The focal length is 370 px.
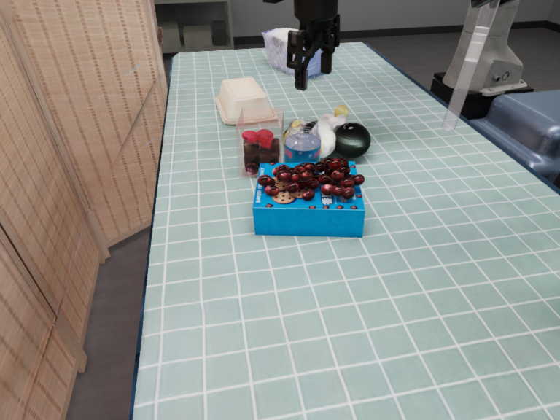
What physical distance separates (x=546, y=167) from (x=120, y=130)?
1.327 m

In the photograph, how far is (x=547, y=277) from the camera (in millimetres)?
511

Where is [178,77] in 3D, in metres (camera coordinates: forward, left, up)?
(1.114, 0.302, 0.394)

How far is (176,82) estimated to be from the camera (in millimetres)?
1087

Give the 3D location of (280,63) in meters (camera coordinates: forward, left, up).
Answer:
(1.150, -0.001, 0.451)

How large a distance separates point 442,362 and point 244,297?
0.243 metres

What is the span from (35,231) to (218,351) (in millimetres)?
844

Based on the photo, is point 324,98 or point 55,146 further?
point 55,146

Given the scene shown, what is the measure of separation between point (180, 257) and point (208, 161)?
0.264 m

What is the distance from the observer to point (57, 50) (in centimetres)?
113.6

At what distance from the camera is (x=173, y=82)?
108.3 centimetres

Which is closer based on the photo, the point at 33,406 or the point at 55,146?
the point at 33,406

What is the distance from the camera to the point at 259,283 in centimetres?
50.2

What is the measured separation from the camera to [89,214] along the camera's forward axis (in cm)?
144.9

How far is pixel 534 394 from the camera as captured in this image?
387mm

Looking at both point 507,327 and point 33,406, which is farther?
point 33,406

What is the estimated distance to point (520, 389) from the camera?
0.391 metres
